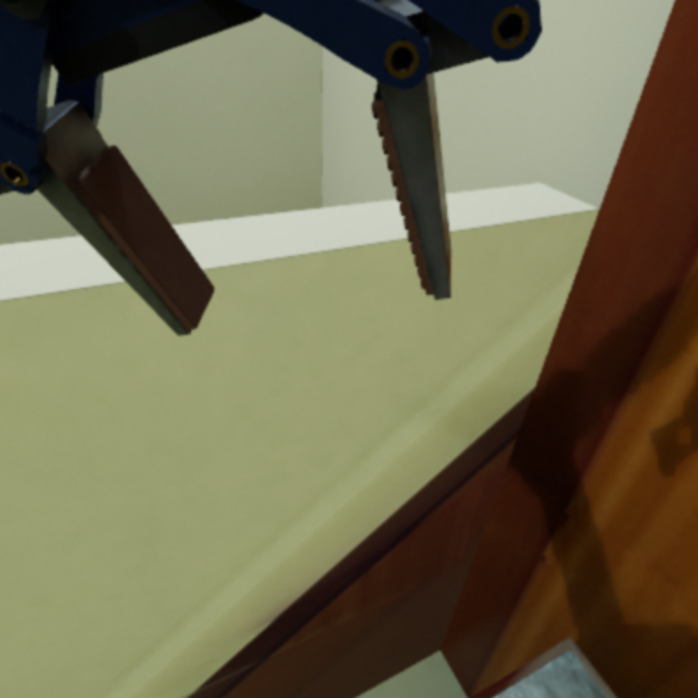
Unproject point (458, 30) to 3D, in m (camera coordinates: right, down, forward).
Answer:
(0.019, -0.053, 0.082)

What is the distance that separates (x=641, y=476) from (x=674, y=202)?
14.12 inches

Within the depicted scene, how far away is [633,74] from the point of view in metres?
0.55

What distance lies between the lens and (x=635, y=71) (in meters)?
0.54

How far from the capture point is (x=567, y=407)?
0.74 m

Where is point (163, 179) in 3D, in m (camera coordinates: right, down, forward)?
(-0.462, -0.424, 1.251)

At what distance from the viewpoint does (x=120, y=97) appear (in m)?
1.12

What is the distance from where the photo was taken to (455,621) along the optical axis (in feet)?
4.15

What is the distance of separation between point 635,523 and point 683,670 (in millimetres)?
211

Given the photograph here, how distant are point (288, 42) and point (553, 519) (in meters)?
1.22

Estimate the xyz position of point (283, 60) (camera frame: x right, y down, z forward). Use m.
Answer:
(-0.157, -0.707, 1.217)

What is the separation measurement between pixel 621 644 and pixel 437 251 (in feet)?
2.94

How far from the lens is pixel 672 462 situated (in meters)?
0.59

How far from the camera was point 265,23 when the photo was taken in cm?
116.0

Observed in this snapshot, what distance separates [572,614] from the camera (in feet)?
2.72

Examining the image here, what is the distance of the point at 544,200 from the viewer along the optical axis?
633 millimetres

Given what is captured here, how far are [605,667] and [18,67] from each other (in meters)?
1.03
